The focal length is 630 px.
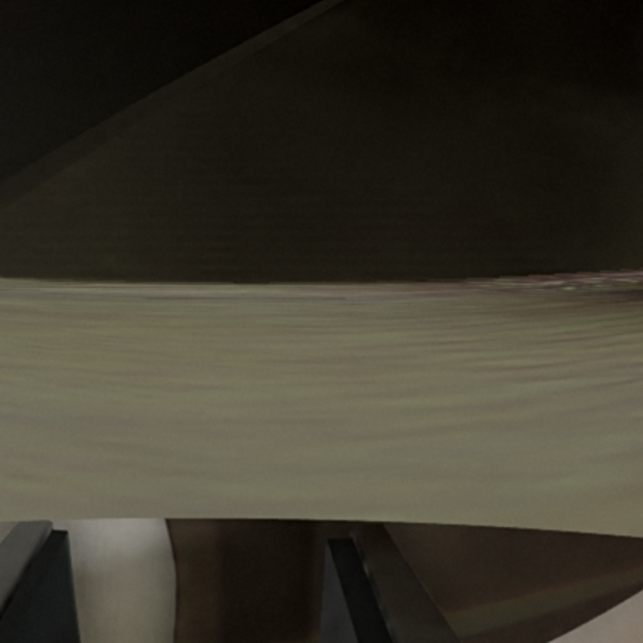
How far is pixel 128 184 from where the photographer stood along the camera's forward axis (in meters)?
0.076

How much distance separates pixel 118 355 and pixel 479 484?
0.97 inches

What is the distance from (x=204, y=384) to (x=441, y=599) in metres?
0.076

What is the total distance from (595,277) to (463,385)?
0.196 ft

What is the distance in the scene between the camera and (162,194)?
7.7cm

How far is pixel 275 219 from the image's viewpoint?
8.0 centimetres

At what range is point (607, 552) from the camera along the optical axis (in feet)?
0.311

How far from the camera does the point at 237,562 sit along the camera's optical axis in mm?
84

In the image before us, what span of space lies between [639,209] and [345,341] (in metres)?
0.068

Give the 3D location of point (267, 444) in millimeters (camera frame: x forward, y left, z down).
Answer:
(23, 2, 5)

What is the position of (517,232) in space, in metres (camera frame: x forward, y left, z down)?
(0.086, -0.028, -0.012)

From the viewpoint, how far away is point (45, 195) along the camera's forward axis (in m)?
0.075

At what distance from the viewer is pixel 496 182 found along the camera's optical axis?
0.084 metres

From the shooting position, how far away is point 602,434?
0.90 inches

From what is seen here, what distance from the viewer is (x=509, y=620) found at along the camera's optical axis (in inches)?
3.69

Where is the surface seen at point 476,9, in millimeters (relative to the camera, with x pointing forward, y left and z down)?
(80, -23, -43)

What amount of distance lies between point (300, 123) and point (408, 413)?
0.060 m
